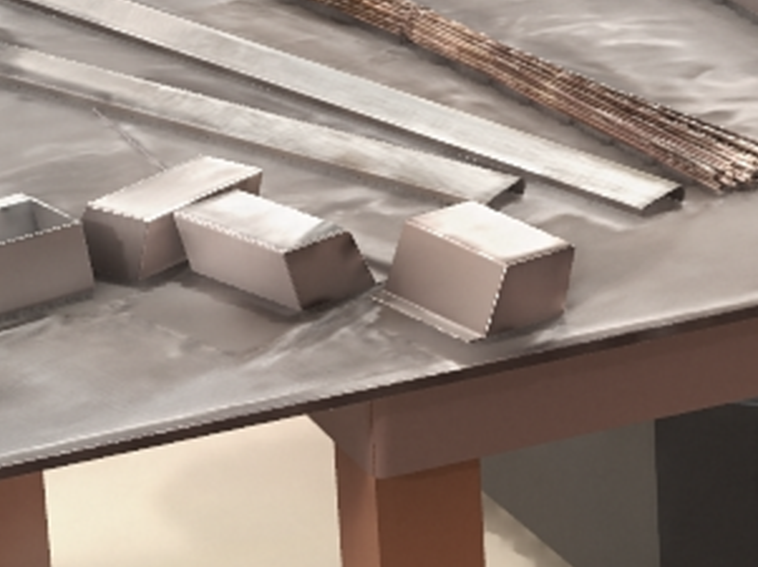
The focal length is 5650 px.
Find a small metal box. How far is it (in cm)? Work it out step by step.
Location: (295, 250)
Edge pixels: (174, 213), (369, 287)
Span in the image = √((369 − 174)² + (287 − 213)²) = 209 px
True span ≈ 11.9 cm
Depth = focal length × true span ÷ span in the image = 5650 × 11.9 ÷ 209 = 321.7 cm
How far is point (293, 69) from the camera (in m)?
3.49
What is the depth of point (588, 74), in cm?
349.9
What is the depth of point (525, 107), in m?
3.44
